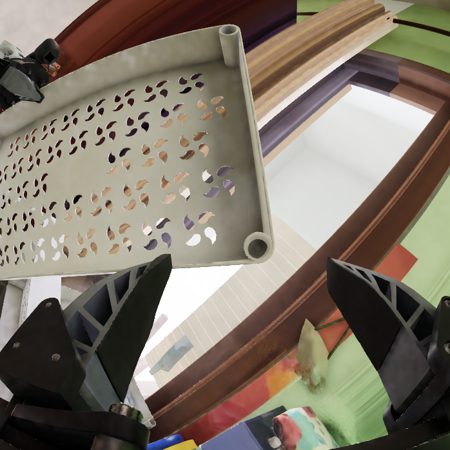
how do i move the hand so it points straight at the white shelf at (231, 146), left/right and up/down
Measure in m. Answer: left 0.009 m, up 0.055 m
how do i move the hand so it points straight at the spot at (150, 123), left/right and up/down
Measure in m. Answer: left 0.083 m, up 0.079 m
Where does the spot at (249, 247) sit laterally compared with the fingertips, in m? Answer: right 0.003 m
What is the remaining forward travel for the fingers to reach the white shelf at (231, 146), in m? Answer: 0.103 m
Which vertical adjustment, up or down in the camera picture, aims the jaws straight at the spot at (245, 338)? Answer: down
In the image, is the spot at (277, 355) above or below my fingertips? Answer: below
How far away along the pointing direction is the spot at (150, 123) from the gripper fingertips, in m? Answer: 0.125 m
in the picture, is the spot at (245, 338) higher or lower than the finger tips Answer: lower
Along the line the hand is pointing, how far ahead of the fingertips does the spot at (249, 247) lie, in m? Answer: 0.044 m
